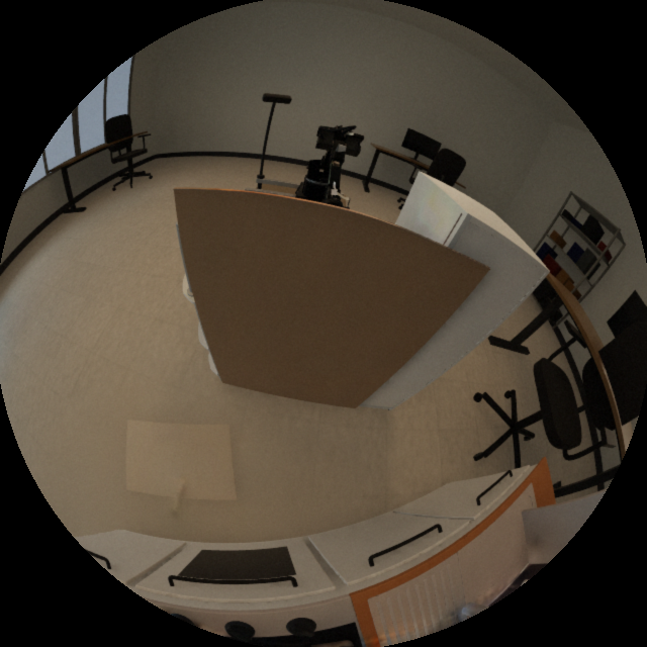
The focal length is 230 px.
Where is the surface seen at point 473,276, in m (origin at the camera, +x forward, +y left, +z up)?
(0.369, -0.293, 0.092)

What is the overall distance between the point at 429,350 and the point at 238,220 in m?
0.559

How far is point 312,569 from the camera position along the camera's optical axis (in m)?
0.291

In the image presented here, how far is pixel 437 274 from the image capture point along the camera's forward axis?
38.1cm

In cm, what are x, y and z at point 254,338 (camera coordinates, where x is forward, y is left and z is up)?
(59.3, 18.7, -4.0)

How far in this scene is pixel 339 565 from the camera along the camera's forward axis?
297 millimetres

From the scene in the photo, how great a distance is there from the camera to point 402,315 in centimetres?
47.6

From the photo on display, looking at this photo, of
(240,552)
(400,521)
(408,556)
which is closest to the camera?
(408,556)

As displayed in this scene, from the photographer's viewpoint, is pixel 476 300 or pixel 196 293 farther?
pixel 196 293

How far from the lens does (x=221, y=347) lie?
65.1 centimetres

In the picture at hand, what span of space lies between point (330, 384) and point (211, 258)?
565mm

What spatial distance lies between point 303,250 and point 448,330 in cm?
39.8

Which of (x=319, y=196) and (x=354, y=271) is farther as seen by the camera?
(x=319, y=196)

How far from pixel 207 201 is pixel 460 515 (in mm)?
908

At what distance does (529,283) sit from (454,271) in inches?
8.75

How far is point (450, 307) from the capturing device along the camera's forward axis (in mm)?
441

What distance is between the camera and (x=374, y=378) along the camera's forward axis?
714 millimetres

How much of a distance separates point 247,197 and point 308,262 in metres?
0.156

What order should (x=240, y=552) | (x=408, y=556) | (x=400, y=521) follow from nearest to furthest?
(x=408, y=556) < (x=240, y=552) < (x=400, y=521)

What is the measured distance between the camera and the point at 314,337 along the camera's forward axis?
0.564 m

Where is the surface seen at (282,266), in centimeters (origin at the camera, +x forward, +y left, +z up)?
(40.4, 7.5, 10.5)

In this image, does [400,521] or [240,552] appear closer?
[240,552]

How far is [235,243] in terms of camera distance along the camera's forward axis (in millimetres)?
368
